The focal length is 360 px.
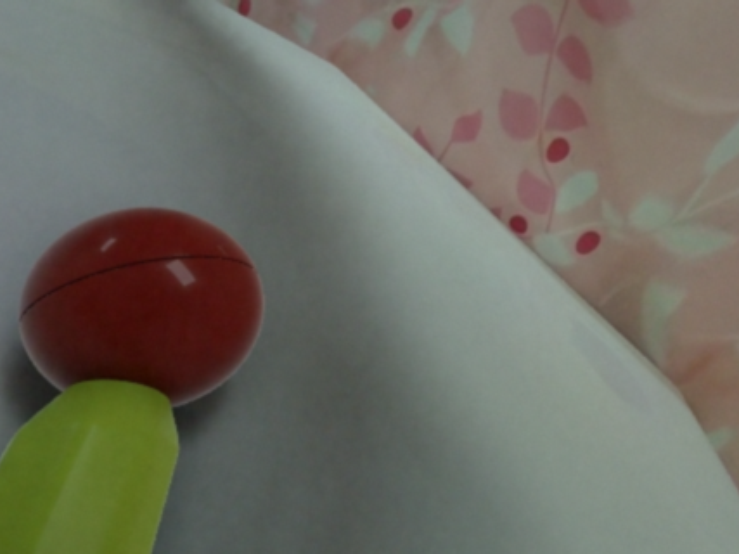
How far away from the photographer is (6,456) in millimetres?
40

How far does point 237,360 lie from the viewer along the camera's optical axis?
0.06 meters

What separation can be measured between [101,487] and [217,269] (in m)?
0.03

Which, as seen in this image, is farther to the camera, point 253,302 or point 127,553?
point 253,302

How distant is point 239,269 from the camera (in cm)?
6.1

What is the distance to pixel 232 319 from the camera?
5.7 cm

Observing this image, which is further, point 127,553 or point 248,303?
point 248,303

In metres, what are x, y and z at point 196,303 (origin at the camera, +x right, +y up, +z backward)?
(-0.027, -0.004, -0.053)

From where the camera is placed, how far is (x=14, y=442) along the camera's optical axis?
0.04 meters

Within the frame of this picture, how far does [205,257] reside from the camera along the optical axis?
2.19 inches

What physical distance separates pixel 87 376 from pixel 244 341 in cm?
2.0

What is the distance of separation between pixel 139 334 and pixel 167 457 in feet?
0.06

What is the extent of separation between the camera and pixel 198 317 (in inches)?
2.08

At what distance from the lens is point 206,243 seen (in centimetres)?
5.7

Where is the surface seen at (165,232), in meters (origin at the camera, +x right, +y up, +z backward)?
(-0.032, 0.007, -0.054)

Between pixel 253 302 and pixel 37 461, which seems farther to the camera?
pixel 253 302

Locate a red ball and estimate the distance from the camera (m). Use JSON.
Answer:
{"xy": [142, 317], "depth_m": 0.049}

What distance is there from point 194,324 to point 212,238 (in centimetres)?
1.5
